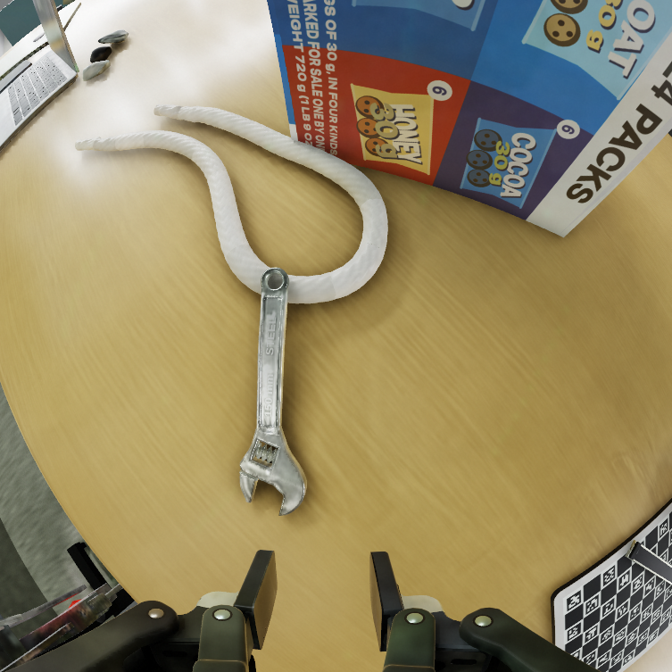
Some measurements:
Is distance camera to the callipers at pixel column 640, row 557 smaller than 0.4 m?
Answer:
Yes
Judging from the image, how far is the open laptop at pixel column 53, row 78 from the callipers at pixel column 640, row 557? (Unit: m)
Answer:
Approximately 0.956 m
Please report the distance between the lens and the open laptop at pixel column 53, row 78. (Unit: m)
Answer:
Approximately 0.288 m
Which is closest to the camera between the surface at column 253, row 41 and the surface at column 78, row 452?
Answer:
The surface at column 78, row 452
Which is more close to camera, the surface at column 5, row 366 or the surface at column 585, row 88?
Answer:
The surface at column 585, row 88
